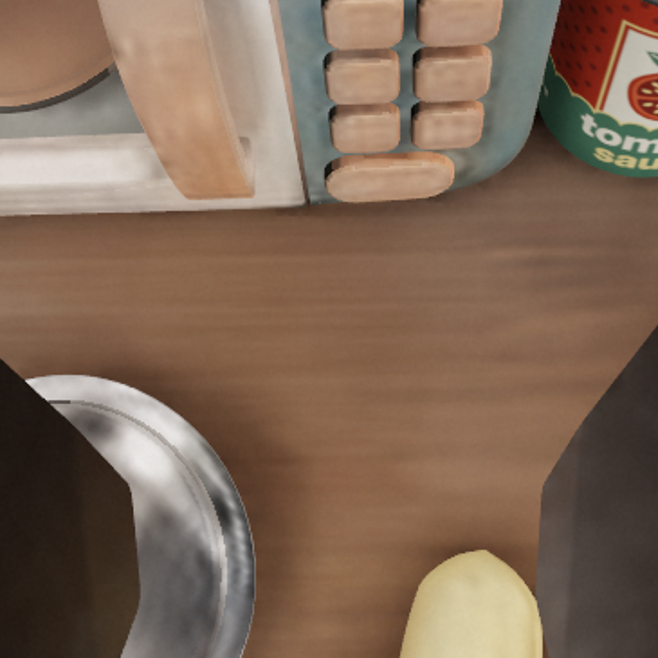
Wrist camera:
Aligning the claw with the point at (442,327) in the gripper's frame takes 2.1 centimetres right and 5.4 centimetres down.
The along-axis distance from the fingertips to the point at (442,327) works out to 19.8 centimetres.
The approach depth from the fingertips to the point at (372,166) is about 19.8 centimetres.
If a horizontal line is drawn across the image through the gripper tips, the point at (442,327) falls above it.
